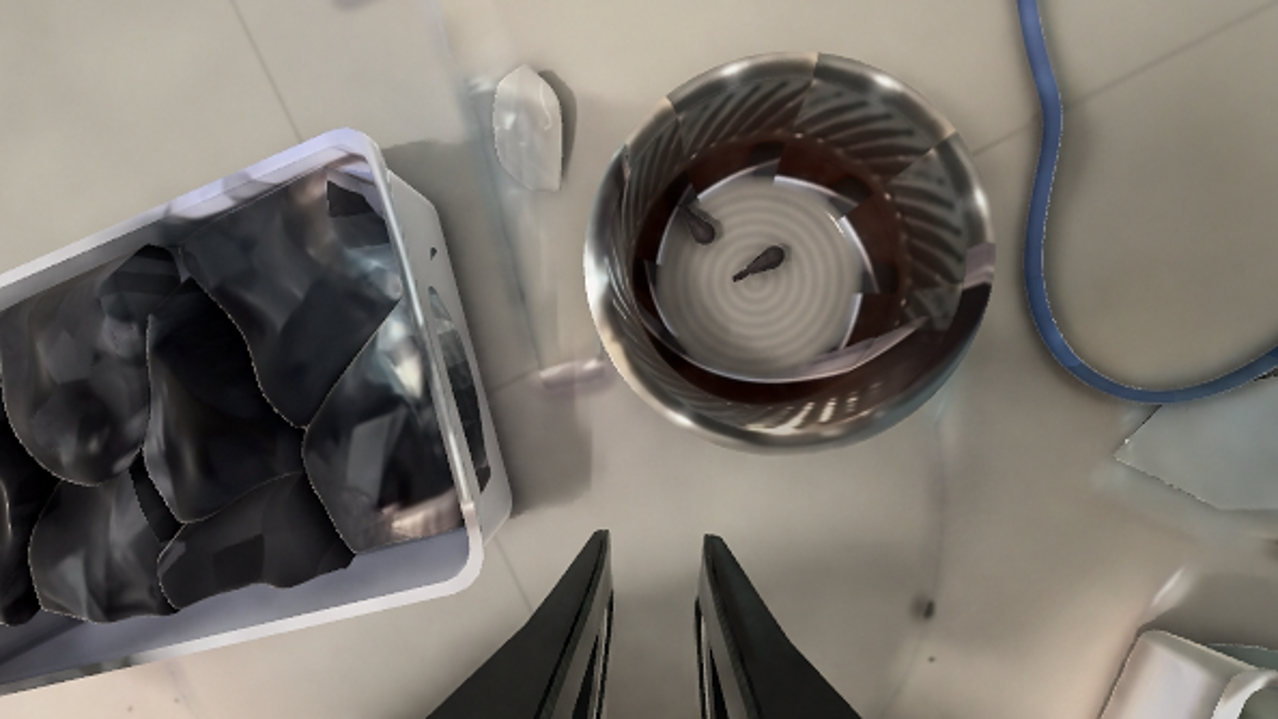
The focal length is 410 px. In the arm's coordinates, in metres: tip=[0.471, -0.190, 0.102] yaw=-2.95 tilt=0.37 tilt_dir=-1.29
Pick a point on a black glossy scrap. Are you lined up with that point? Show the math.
Black glossy scrap: pixel (313, 280)
Where the gripper would land: (665, 431)
Offset right in the picture ~ -0.173 m
Offset up in the picture ~ 0.079 m
Picture right, in the arm's axes = (cos(yaw), sin(yaw)) = (cos(-2.95), sin(-2.95)) = (-0.982, -0.190)
Picture up, in the arm's axes = (-sin(yaw), cos(yaw)) = (0.190, -0.982)
Move = offset right * picture right + offset up * picture up = -0.173 * (-0.982, -0.190) + 0.079 * (0.190, -0.982) = (0.185, -0.045) m
Target = tip + move = (0.471, -0.190) + (0.185, -0.045) = (0.656, -0.235) m
Distance to move = sqrt(0.185**2 + (-0.045)**2) = 0.190 m
Lined up (within 0.02 m)? 0.190 >= 0.02, so no
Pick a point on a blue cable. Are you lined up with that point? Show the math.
Blue cable: pixel (1063, 349)
Where the gripper would land: (665, 431)
Offset right in the picture ~ 0.213 m
Offset up in the picture ~ 0.053 m
Picture right, in the arm's axes = (cos(yaw), sin(yaw)) = (cos(-2.95), sin(-2.95)) = (-0.982, -0.190)
Picture up, in the arm's axes = (-sin(yaw), cos(yaw)) = (0.190, -0.982)
Move = offset right * picture right + offset up * picture up = 0.213 * (-0.982, -0.190) + 0.053 * (0.190, -0.982) = (-0.199, -0.093) m
Target = tip + move = (0.471, -0.190) + (-0.199, -0.093) = (0.272, -0.283) m
Distance to move = sqrt((-0.199)**2 + (-0.093)**2) = 0.220 m
Lined up (within 0.02 m)? 0.220 >= 0.02, so no
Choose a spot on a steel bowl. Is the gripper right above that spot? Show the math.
Steel bowl: pixel (835, 125)
Where the gripper would land: (665, 431)
Offset right in the picture ~ 0.078 m
Offset up in the picture ~ 0.157 m
Picture right, in the arm's axes = (cos(yaw), sin(yaw)) = (cos(-2.95), sin(-2.95)) = (-0.982, -0.190)
Picture up, in the arm's axes = (-sin(yaw), cos(yaw)) = (0.190, -0.982)
Move = offset right * picture right + offset up * picture up = 0.078 * (-0.982, -0.190) + 0.157 * (0.190, -0.982) = (-0.047, -0.169) m
Target = tip + move = (0.471, -0.190) + (-0.047, -0.169) = (0.424, -0.359) m
Distance to move = sqrt((-0.047)**2 + (-0.169)**2) = 0.175 m
Lined up (within 0.02 m)? 0.175 >= 0.02, so no
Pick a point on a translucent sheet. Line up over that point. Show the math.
Translucent sheet: pixel (1220, 446)
Where the gripper would land: (665, 431)
Offset right in the picture ~ 0.300 m
Offset up in the picture ~ 0.003 m
Picture right, in the arm's axes = (cos(yaw), sin(yaw)) = (cos(-2.95), sin(-2.95)) = (-0.982, -0.190)
Picture up, in the arm's axes = (-sin(yaw), cos(yaw)) = (0.190, -0.982)
Move = offset right * picture right + offset up * picture up = 0.300 * (-0.982, -0.190) + 0.003 * (0.190, -0.982) = (-0.294, -0.060) m
Target = tip + move = (0.471, -0.190) + (-0.294, -0.060) = (0.177, -0.250) m
Distance to move = sqrt((-0.294)**2 + (-0.060)**2) = 0.300 m
Lined up before moving (within 0.02 m)? 0.300 >= 0.02, so no
